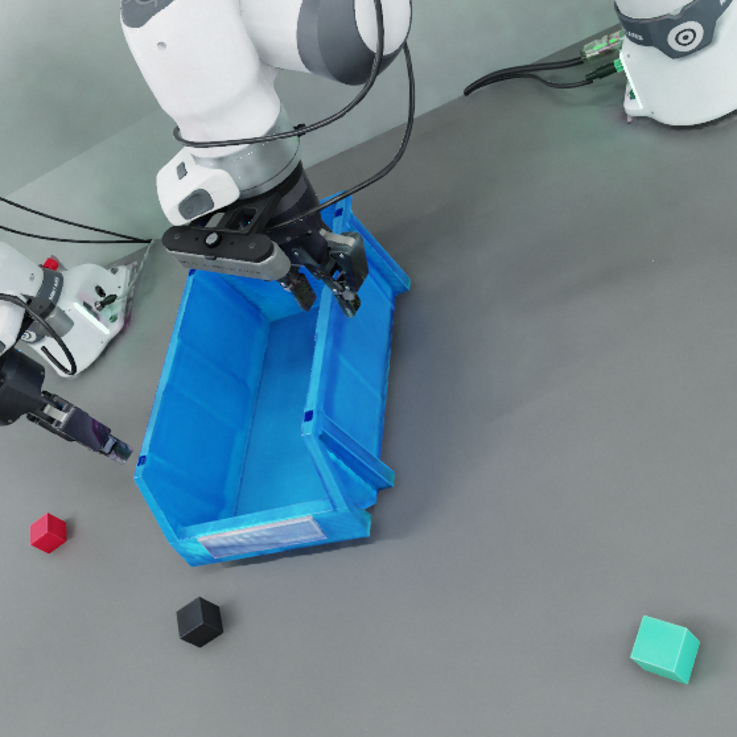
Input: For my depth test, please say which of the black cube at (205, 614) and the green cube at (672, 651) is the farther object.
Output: The black cube sits farther back.
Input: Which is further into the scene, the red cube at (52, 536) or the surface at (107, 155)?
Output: The surface at (107, 155), by depth.
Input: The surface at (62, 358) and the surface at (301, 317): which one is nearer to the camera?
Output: The surface at (301, 317) sits closer.
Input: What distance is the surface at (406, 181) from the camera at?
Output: That's 122.4 centimetres.
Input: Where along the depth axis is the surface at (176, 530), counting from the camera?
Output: Looks like 97.2 centimetres.
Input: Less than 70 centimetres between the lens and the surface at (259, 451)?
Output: Nope.
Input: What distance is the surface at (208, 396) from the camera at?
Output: About 107.2 centimetres from the camera.
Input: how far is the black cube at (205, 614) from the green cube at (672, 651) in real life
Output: approx 51.1 centimetres
